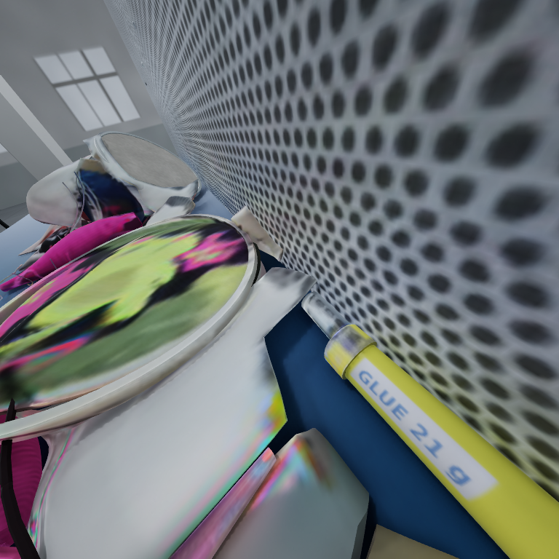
(1) How much further from the camera does the small translucent cylinder at (x=324, y=310) appear to be than the yellow glue stick at (x=449, y=458) (metres)?
Solution: About 0.066 m.
(2) If you measured from the camera, would point (x=60, y=180) or point (x=298, y=296) be closer?
Solution: Point (x=298, y=296).
(3) From the camera, how far is point (x=127, y=398) (metres)?
Solution: About 0.110 m.
(4) What distance is there between the yellow glue stick at (x=449, y=458) and the small translucent cylinder at (x=324, y=310) (metres)?
Solution: About 0.086 m.
(5) Is point (x=225, y=342) more distant from the camera than 0.097 m?
Solution: Yes.
